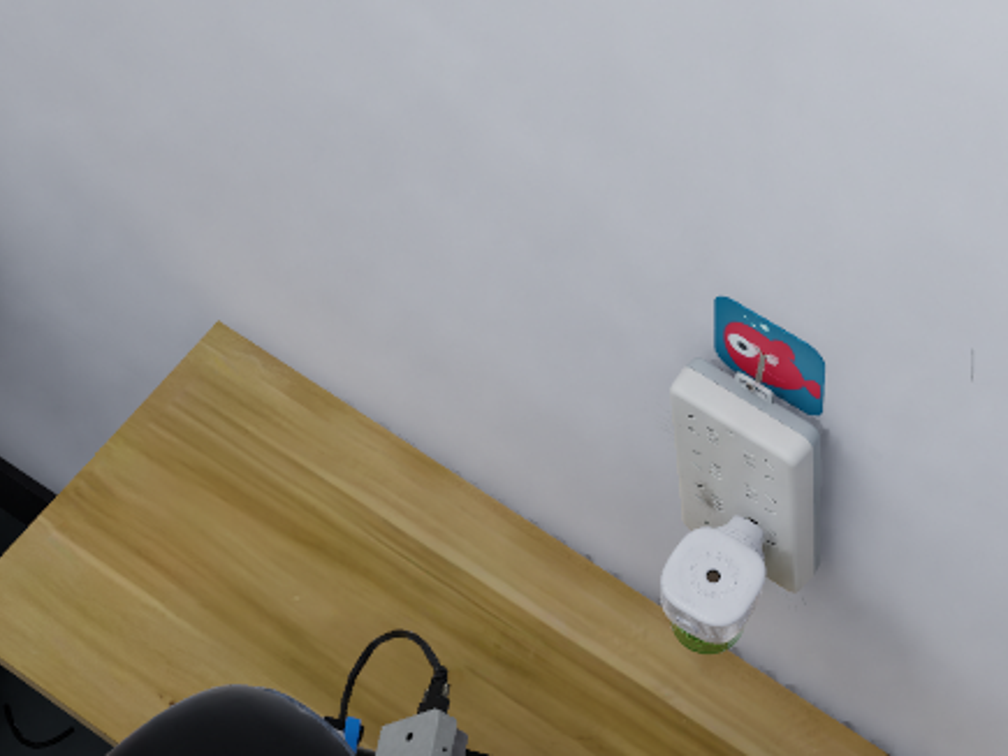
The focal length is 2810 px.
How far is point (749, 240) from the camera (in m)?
1.478
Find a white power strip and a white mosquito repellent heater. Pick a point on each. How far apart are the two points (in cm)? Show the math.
White power strip: pixel (724, 464), depth: about 162.0 cm
White mosquito repellent heater: pixel (733, 546), depth: about 163.4 cm
Gap in the image plane: about 4.8 cm
Depth gap = 163.4 - 162.0 = 1.4 cm
Straight-line distance = sqrt(gap in the image plane^2 + depth gap^2) = sqrt(4.8^2 + 1.4^2) = 5.0 cm
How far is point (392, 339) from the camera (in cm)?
187.2
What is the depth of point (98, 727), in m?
1.863
